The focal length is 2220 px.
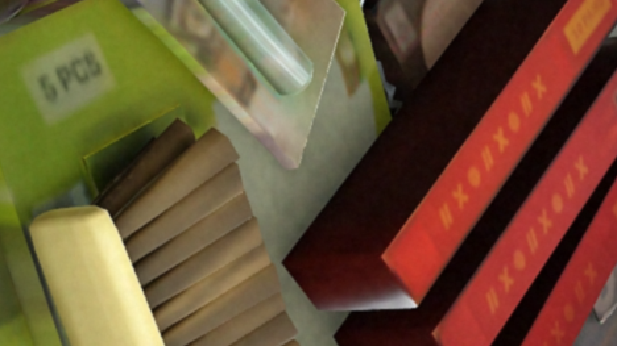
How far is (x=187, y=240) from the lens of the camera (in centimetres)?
80.2

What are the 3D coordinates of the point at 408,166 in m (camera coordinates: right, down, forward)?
(0.041, -0.003, 0.903)

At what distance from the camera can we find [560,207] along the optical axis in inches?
37.20

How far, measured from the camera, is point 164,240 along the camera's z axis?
0.794 m

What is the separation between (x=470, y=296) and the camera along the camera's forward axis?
89.3cm

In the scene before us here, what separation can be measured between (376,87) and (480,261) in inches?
3.61

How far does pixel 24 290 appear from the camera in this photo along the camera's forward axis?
31.26 inches

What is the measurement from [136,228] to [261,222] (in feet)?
0.333

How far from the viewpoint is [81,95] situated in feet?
2.666

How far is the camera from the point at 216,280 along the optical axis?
811 millimetres

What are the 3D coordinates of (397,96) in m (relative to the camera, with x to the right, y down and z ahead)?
(0.039, -0.033, 0.967)

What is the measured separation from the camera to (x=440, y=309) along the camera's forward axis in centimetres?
88.4

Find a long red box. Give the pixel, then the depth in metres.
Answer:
(409, 174), 0.897 metres

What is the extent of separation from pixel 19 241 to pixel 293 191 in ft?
0.476

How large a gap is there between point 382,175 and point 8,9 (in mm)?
183
